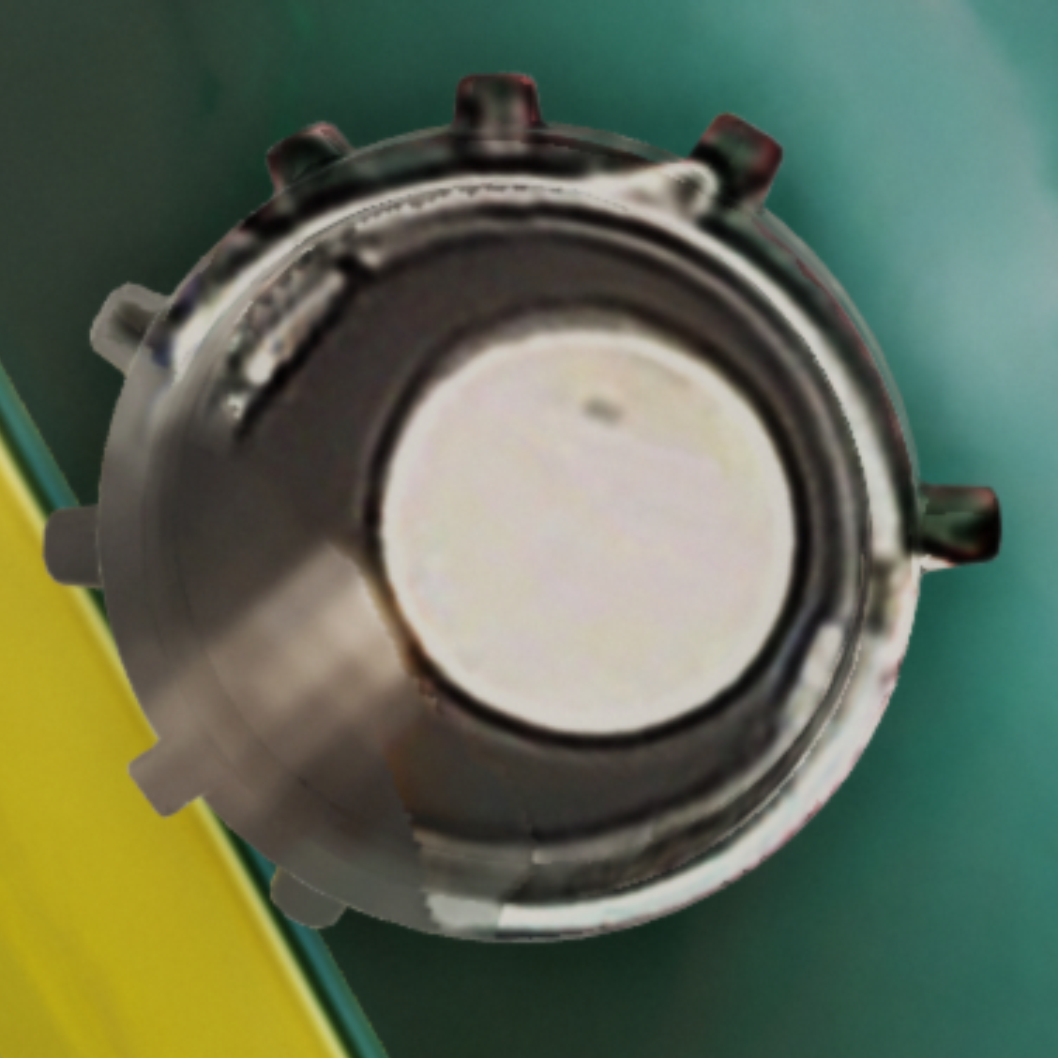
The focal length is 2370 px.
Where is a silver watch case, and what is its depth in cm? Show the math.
Pixel: (564, 375)
Edge pixels: (267, 153), (719, 888)
Size in pixels = sqrt((719 - 267)**2 + (888 - 153)**2) = 863 px
Real size ~ 4.9 cm
Distance = focal length * real size / size in pixels = 2370 * 4.9 / 863 = 13.5 cm
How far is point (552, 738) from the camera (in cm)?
14.6
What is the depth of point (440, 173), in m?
0.131
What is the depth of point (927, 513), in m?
0.136
